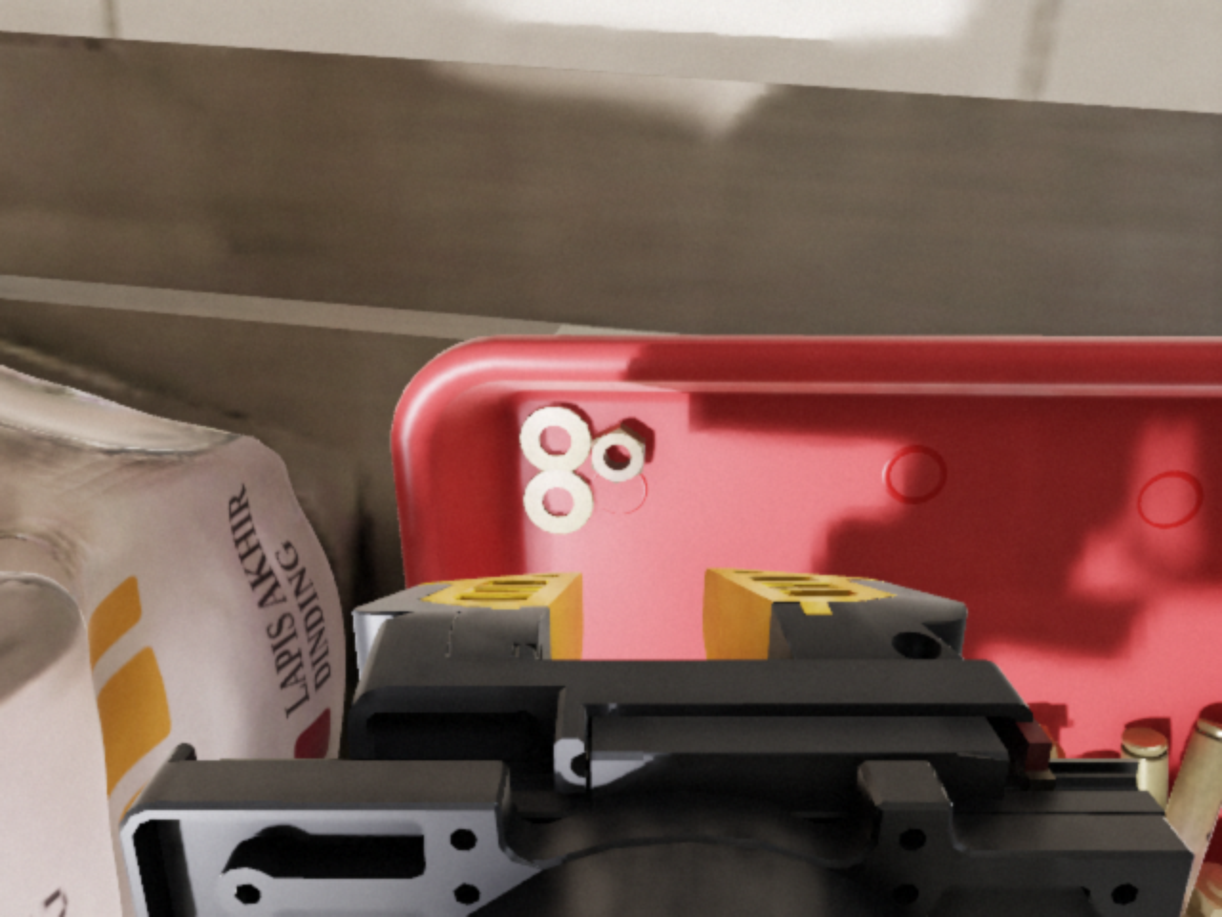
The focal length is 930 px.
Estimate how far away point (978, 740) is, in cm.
9.1
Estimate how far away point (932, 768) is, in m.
0.087
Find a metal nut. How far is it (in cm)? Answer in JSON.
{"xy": [638, 444], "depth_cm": 23.7}
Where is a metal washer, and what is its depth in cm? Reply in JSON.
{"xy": [537, 423], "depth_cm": 24.2}
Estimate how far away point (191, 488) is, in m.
0.278
